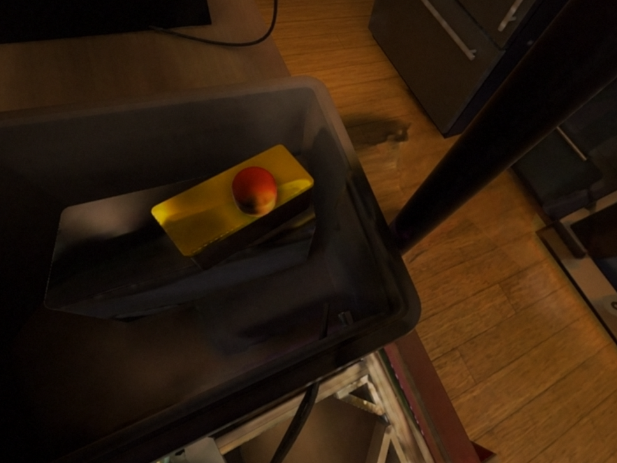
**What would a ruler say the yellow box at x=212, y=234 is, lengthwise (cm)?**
about 10.4 cm

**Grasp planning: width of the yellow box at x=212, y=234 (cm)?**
about 6.1 cm

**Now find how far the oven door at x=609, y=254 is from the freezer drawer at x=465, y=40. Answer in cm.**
about 100.0 cm

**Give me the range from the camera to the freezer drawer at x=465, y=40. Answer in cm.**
about 122.4 cm

